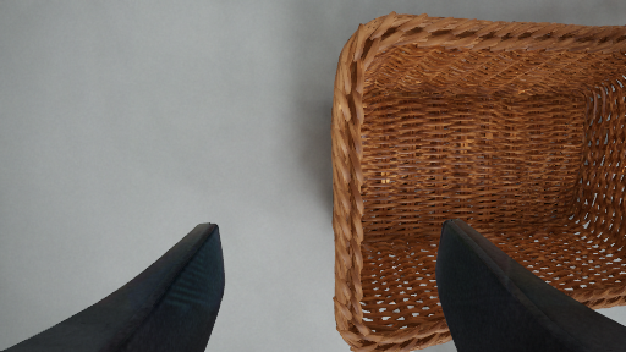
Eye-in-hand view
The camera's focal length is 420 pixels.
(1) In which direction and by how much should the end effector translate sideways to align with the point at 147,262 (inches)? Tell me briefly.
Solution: Something like 4.6 in to the left.
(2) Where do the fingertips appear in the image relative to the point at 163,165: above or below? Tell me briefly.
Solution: In the image, the fingertips are below the point at 163,165.
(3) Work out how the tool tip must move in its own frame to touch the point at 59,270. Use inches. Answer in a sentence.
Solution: Shift 6.6 in to the left, 3.8 in down and 4.2 in forward.
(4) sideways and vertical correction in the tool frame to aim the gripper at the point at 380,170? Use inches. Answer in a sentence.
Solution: The in-plane displacement from the gripper axis to the point at 380,170 amounts to 1.6 in to the right and 2.1 in down.
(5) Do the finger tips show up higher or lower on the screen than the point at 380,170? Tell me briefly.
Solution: In the frame, the finger tips appear lower than the point at 380,170.
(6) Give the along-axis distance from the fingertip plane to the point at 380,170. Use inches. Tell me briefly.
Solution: About 6.8 in, forward only.
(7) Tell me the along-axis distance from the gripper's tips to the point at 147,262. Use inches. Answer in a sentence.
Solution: That'd be 4.9 in.
